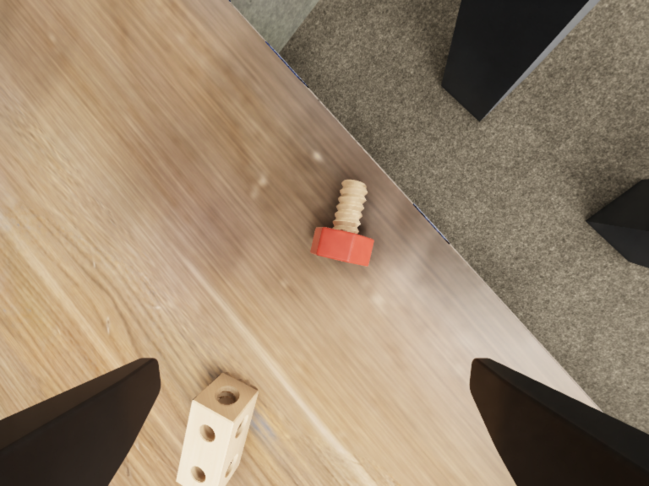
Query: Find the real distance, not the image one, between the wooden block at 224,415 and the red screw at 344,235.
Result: 115 mm
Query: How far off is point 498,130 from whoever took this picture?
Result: 752 mm
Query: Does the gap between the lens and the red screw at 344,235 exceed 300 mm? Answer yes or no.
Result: no
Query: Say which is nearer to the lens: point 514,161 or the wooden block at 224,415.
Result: the wooden block at 224,415
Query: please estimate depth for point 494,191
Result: 776 mm
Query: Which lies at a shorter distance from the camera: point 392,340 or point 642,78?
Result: point 392,340
